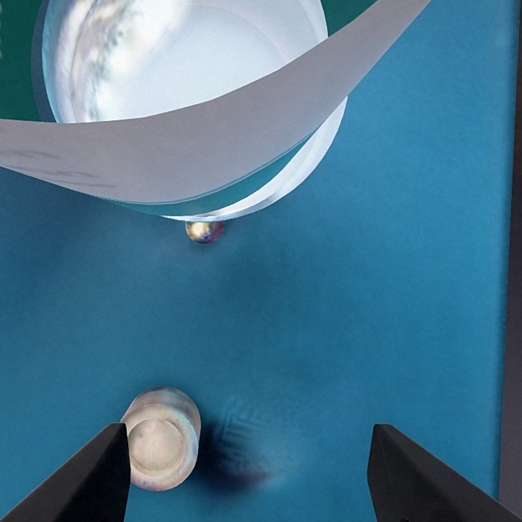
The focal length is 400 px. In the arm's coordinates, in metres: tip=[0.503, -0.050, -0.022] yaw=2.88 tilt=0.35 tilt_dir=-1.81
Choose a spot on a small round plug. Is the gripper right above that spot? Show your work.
Small round plug: at (156, 452)
Spot straight below the gripper: (243, 384)
Error right in the image ≈ -0.023 m
Error up in the image ≈ -0.013 m
Image right, in the arm's axes = (cos(yaw), sin(yaw)) = (cos(2.88), sin(2.88)) = (-0.966, 0.259)
Image up, in the arm's axes = (-sin(yaw), cos(yaw)) = (-0.259, -0.966)
Move = error right * image right + error up * image up = -0.023 * (-0.966, 0.259) + (-0.013) * (-0.259, -0.966) = (0.026, 0.007) m
Target = tip + move = (0.503, -0.050) + (0.026, 0.007) = (0.529, -0.043) m
Distance to move = sqrt(0.026^2 + 0.007^2) = 0.027 m
Lined up (within 0.02 m)? 0.027 >= 0.02, so no
